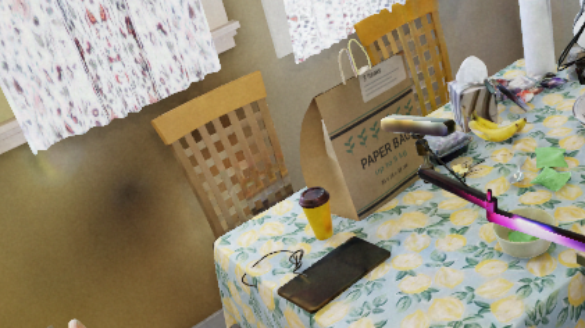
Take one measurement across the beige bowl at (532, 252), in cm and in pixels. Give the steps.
Actual size ≈ 11.3 cm
Opposite edges: (496, 237), (543, 252)
Apparent size = √((543 - 496)² + (252 - 237)²) = 49 px
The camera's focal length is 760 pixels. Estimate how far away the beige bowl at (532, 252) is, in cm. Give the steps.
Depth = focal length · actual size / apparent size = 760 · 11.3 / 49 = 175.3 cm
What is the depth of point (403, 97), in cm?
207.4
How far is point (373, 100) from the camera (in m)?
2.004
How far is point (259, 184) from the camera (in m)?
2.731
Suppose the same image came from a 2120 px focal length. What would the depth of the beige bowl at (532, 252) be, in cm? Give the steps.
Depth = focal length · actual size / apparent size = 2120 · 11.3 / 49 = 488.9 cm
